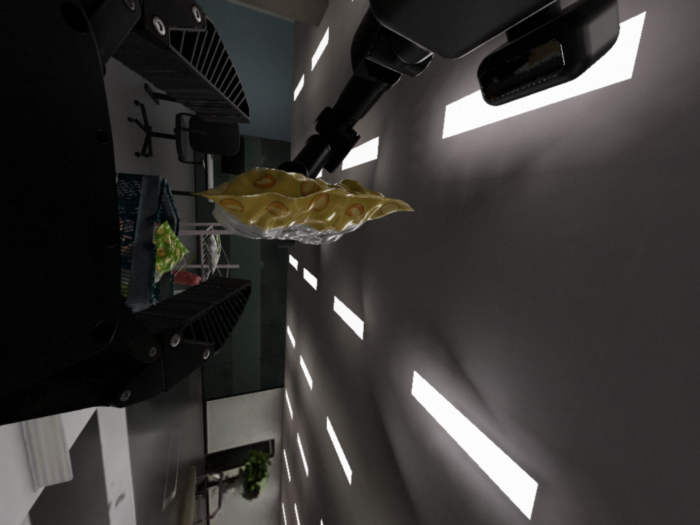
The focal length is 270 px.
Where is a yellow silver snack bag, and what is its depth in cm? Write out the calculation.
Position in the image: (297, 206)
Edge pixels: (205, 197), (384, 215)
Apparent size = sqrt((384 - 205)^2 + (215 - 197)^2) = 180 px
Real size ≈ 16.4 cm
Distance from the camera = focal length * real size / apparent size = 270 * 16.4 / 180 = 24.6 cm
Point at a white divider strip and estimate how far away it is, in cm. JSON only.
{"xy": [39, 434], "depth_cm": 44.9}
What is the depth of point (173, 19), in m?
0.098
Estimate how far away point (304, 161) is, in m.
0.697
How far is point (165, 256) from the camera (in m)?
0.641
